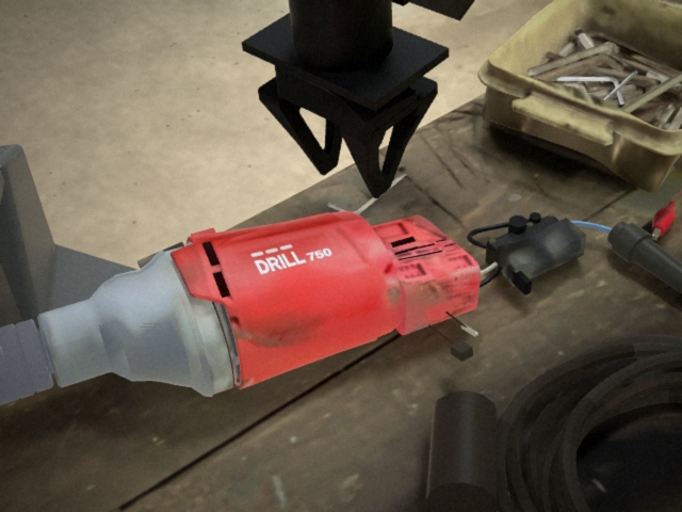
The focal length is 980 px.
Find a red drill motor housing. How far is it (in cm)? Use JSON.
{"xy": [313, 264], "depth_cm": 51.2}
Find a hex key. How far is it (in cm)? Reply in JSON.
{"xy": [572, 68], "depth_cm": 71.6}
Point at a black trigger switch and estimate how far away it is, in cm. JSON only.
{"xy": [521, 261], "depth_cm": 57.1}
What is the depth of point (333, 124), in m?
0.628
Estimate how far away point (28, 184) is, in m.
1.078
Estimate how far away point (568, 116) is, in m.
0.632
